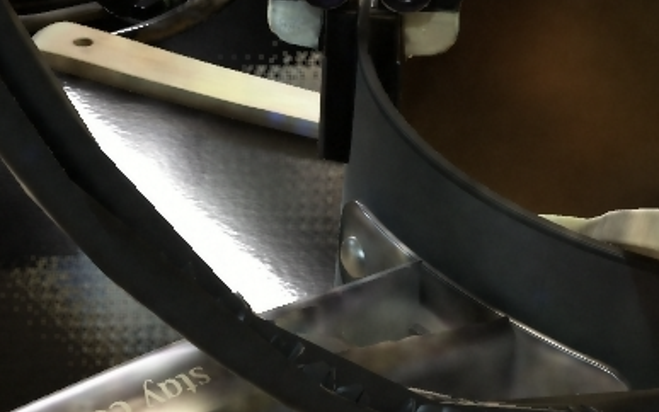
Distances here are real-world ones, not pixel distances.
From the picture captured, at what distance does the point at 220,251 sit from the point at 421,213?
238 mm

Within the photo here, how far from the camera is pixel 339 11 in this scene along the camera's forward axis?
38.6 centimetres

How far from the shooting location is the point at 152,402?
304 mm

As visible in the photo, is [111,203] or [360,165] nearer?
[111,203]

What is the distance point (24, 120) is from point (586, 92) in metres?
0.335

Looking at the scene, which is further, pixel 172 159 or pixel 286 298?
pixel 172 159

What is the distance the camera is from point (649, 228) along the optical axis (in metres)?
0.295

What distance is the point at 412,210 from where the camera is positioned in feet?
1.211

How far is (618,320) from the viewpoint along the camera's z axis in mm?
342

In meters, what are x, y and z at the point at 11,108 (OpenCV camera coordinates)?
(-0.031, -0.010, 0.181)

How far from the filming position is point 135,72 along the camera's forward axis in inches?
26.85

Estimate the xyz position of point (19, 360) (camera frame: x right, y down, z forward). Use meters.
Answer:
(-0.092, 0.046, 0.547)

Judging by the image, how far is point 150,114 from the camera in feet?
2.217

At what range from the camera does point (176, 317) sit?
19.6cm

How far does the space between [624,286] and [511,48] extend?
0.155 metres

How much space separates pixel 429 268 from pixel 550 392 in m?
0.035

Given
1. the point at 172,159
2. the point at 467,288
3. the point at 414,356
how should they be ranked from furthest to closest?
the point at 172,159 > the point at 467,288 > the point at 414,356

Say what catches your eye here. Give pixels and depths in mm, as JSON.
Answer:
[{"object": "slotted wooden spatula", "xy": [96, 57], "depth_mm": 690}]
